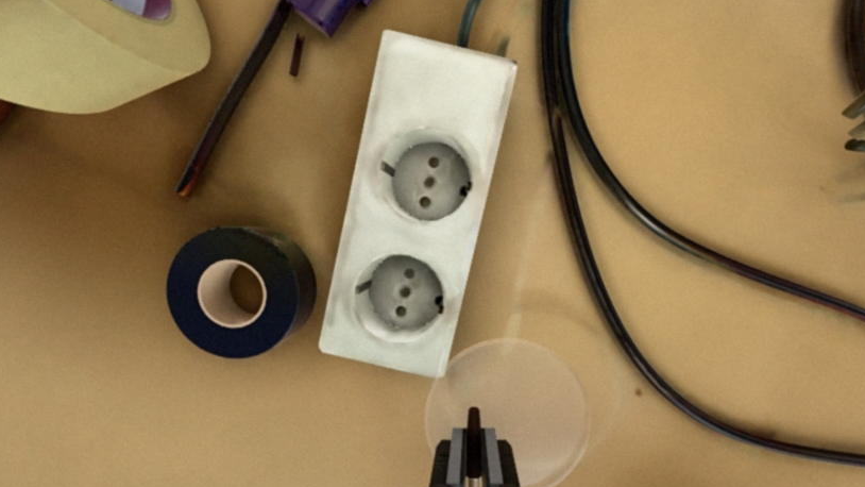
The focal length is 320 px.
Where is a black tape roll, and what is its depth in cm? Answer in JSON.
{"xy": [285, 266], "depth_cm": 15.9}
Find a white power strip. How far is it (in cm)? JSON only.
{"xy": [430, 89], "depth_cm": 13.0}
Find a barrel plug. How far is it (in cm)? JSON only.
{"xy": [476, 457], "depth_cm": 15.1}
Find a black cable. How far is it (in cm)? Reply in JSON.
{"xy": [795, 288], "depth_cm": 17.0}
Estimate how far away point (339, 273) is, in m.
0.14
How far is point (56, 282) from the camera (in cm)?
18.1
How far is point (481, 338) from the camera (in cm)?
18.1
